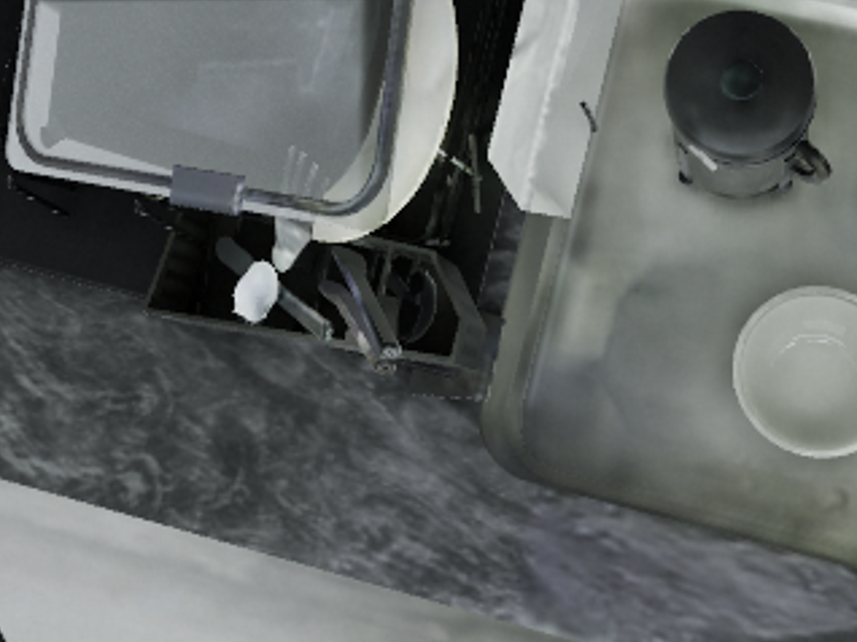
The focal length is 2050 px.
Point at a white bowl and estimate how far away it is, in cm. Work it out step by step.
Location: (801, 354)
Edge pixels: (819, 285), (819, 457)
Span in the image = 457 − 285 = 172 px
True span ≈ 11.5 cm
Distance from the camera = focal length × true span / span in the image = 2050 × 11.5 / 172 = 137.1 cm
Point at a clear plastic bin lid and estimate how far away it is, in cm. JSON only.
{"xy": [200, 71], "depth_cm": 119.0}
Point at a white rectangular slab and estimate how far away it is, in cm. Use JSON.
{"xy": [575, 44], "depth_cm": 134.5}
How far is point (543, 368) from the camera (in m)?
1.458
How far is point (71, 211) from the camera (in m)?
1.389
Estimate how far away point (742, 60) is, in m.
1.252
